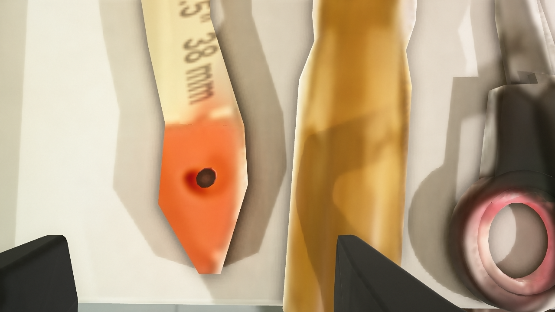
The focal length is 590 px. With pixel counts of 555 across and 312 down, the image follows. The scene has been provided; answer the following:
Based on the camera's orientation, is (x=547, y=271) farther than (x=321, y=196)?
Yes

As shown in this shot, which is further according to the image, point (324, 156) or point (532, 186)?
point (532, 186)

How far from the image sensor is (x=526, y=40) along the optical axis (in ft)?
0.542

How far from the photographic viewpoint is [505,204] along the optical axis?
156 millimetres

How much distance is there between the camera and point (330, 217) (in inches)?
5.23

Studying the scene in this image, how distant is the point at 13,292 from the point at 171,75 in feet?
0.270

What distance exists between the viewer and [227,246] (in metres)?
0.143

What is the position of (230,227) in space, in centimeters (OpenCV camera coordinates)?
(-1.1, 1.7, 14.4)

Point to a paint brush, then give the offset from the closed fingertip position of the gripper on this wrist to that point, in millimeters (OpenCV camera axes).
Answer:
(194, 144), offset (-9, -21, 52)

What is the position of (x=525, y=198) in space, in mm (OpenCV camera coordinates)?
(66, 11, 157)

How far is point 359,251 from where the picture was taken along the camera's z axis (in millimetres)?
77

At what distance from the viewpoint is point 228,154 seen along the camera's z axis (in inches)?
5.71

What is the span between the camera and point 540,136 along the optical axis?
0.159 meters

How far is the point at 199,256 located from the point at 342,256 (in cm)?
6.8

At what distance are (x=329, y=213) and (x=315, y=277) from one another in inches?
0.58

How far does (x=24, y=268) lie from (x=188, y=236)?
6.9cm

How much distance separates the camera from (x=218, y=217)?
14.3 cm
